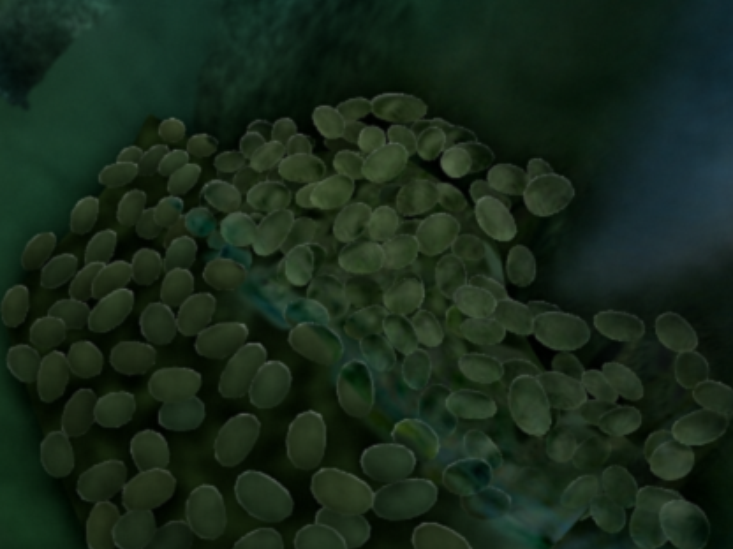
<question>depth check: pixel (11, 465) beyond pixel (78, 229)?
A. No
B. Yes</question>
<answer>A</answer>
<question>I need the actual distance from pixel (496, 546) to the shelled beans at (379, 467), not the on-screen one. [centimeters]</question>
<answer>3.0 cm</answer>
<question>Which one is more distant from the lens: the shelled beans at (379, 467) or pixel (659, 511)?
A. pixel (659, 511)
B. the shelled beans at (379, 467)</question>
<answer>B</answer>
